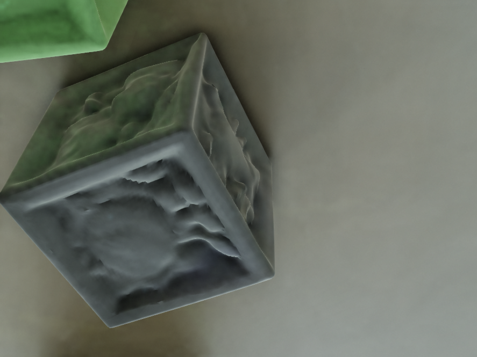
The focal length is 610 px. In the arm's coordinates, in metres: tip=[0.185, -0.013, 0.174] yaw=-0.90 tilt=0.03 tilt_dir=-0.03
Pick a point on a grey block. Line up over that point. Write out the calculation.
Grey block: pixel (146, 215)
Going straight down, the gripper lands at: (263, 29)
Offset right in the image ≈ -0.032 m
Offset up in the image ≈ -0.029 m
Image right, in the arm's axes = (cos(yaw), sin(yaw)) = (cos(-0.90), sin(-0.90)) = (0.622, -0.783)
Image up, in the arm's axes = (-sin(yaw), cos(yaw)) = (0.783, 0.622)
Move = offset right × image right + offset up × image up = -0.032 × (0.622, -0.783) + (-0.029) × (0.783, 0.622) = (-0.043, 0.007) m
Target = tip + move = (0.185, -0.013) + (-0.043, 0.007) = (0.142, -0.006) m
Length of the move = √((-0.043)² + 0.007²) = 0.044 m
Already lined up (within 0.02 m)? 0.044 ≥ 0.02, so no
